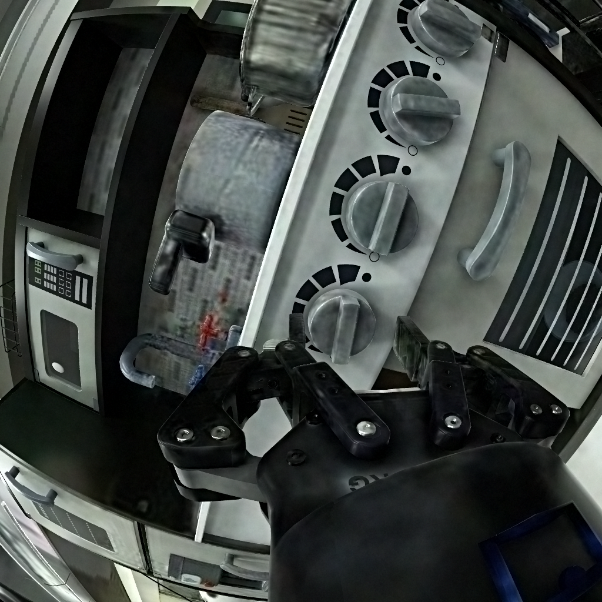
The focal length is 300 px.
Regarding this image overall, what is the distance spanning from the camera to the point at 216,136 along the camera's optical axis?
0.205 m

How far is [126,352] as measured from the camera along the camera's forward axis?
1.209 ft

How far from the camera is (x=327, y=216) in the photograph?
17.0cm

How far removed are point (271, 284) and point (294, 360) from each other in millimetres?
66

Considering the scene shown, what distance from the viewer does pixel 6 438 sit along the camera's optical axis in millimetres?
252

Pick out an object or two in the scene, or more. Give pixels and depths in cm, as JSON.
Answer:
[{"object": "grey pot", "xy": [247, 201], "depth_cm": 22.0}, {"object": "hob knob", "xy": [337, 335], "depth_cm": 17.0}]

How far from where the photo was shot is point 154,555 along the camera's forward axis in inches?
12.34

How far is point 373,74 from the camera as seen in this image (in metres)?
0.140

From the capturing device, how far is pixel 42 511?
0.971 ft

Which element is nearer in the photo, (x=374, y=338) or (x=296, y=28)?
(x=296, y=28)

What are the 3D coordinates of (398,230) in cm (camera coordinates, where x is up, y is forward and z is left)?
(4.0, 16.0, -5.5)

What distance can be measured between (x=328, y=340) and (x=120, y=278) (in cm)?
32.7

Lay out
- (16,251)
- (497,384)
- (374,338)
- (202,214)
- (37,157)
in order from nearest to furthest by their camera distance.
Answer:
(497,384) → (374,338) → (202,214) → (37,157) → (16,251)

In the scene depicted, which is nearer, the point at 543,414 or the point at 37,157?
the point at 543,414

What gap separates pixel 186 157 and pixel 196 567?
529 millimetres

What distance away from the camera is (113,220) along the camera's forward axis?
0.975 ft

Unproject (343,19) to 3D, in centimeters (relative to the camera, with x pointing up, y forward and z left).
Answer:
(16.7, 12.1, -2.5)

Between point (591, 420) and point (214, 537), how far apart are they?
550mm
